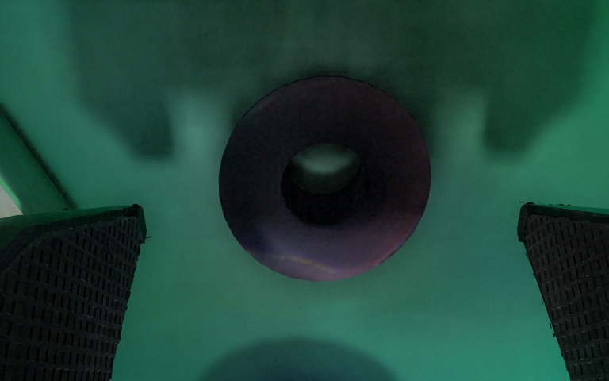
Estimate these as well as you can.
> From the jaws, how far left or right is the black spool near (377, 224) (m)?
right by 0.009
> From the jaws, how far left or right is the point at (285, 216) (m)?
left by 0.005
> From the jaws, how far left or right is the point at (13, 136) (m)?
left by 0.052
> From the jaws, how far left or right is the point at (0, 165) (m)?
left by 0.051
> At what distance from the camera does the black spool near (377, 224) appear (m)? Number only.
0.087
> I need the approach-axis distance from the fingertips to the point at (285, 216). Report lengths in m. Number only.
0.007
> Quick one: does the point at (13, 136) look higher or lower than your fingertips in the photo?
higher
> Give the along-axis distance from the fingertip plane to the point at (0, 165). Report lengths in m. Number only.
0.012
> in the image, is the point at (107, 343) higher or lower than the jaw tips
lower
